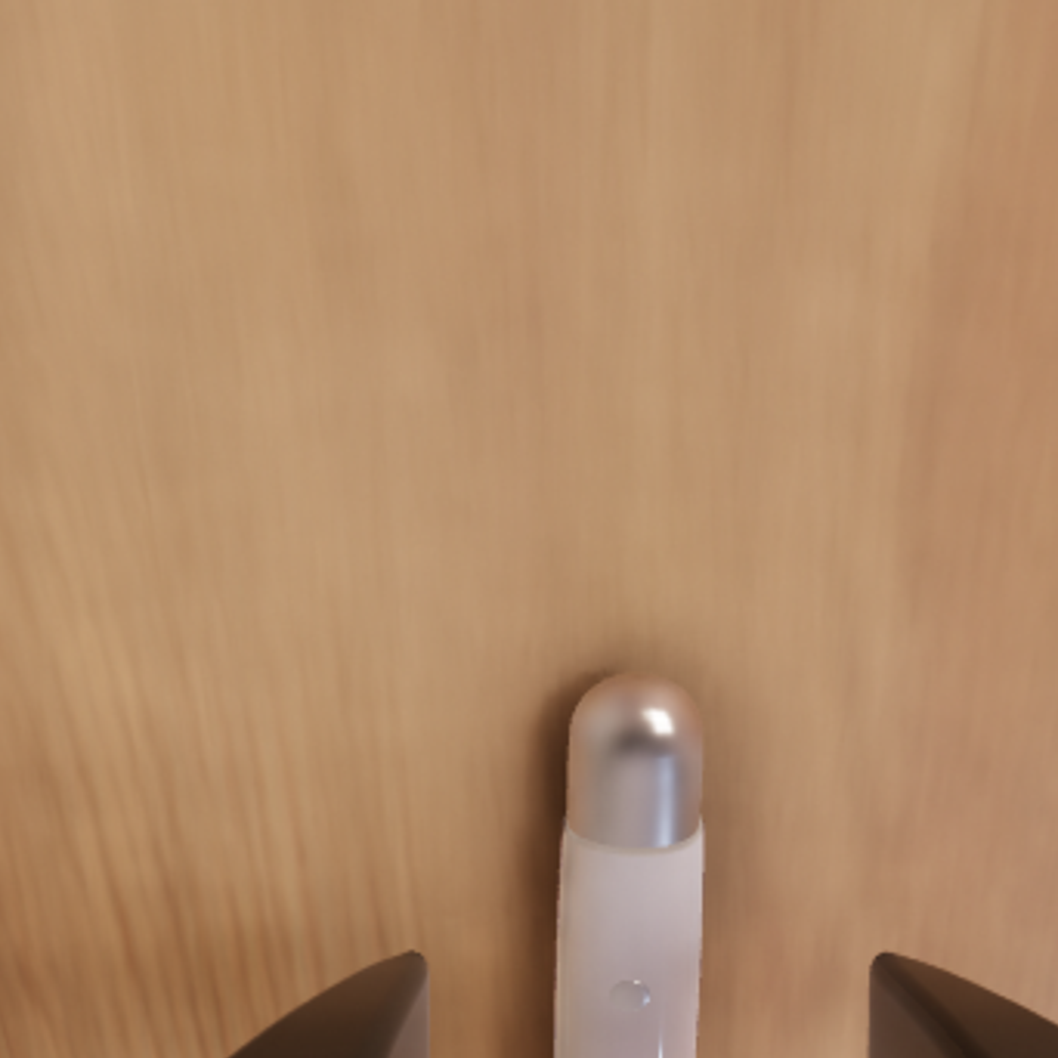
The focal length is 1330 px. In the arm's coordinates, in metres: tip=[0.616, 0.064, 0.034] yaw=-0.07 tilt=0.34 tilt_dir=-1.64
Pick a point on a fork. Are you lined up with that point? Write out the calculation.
Fork: pixel (626, 793)
Spot straight below the gripper: (645, 919)
Offset right in the picture ≈ -0.002 m
Offset up in the picture ≈ 0.014 m
Picture right, in the arm's axes = (cos(yaw), sin(yaw)) = (cos(-0.07), sin(-0.07)) = (0.998, -0.070)
Picture up, in the arm's axes = (-sin(yaw), cos(yaw)) = (0.070, 0.998)
Move = offset right × picture right + offset up × picture up = -0.002 × (0.998, -0.070) + 0.014 × (0.070, 0.998) = (-0.001, 0.014) m
New position = tip + move = (0.616, 0.064) + (-0.001, 0.014) = (0.615, 0.078) m
Length of the move = √((-0.001)² + 0.014²) = 0.014 m
Lined up (within 0.02 m)? 0.014 < 0.02, so yes
